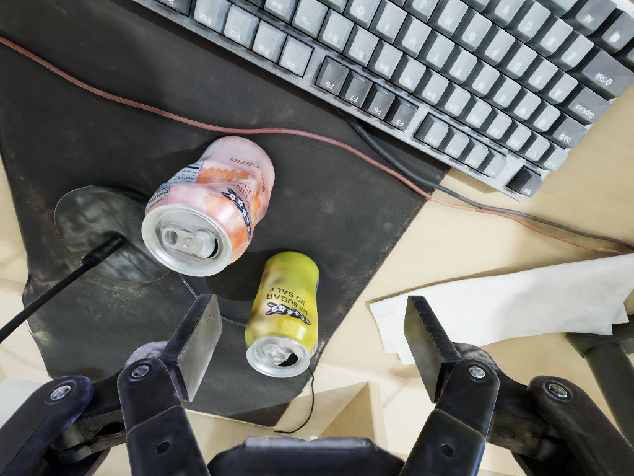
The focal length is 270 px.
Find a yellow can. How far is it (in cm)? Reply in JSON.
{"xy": [282, 328], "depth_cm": 22.4}
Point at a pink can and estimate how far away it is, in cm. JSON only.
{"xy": [202, 207], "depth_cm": 15.7}
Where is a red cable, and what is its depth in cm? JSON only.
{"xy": [414, 187], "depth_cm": 25.7}
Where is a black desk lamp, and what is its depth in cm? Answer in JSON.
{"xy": [102, 213], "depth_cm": 27.5}
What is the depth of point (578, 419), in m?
0.068
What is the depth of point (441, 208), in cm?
28.1
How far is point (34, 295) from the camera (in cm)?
35.5
